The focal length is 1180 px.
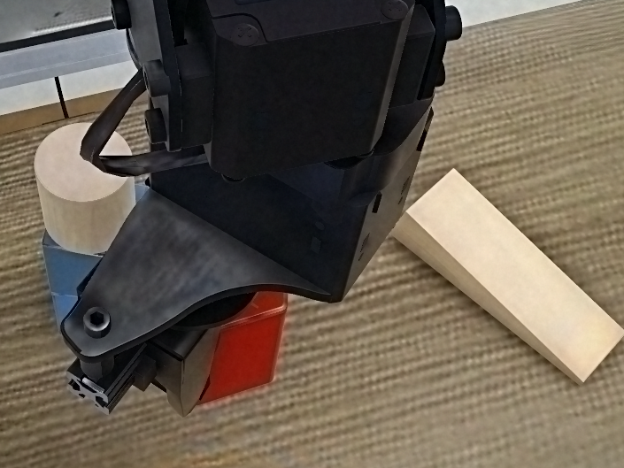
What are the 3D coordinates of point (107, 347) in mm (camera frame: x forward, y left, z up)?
(221, 39, -21)

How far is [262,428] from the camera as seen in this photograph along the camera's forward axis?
0.406 m

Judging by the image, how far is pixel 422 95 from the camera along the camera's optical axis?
0.189 meters

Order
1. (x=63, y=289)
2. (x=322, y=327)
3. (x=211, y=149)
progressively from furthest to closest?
(x=322, y=327) → (x=63, y=289) → (x=211, y=149)

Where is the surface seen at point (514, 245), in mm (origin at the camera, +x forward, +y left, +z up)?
(442, -76, -4)

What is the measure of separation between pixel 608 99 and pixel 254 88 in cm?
36.3

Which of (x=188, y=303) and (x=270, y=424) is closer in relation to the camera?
(x=188, y=303)

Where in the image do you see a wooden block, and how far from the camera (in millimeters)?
(430,224), 438 millimeters

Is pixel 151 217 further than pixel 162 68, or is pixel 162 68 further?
pixel 151 217

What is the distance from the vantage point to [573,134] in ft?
1.615

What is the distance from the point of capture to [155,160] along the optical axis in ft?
0.696

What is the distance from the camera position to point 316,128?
183 millimetres

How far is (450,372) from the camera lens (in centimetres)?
42.5

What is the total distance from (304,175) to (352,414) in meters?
0.224

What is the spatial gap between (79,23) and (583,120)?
214mm

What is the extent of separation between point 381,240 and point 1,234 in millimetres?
238

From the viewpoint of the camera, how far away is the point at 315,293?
0.232 m

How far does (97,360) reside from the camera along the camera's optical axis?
0.221 metres
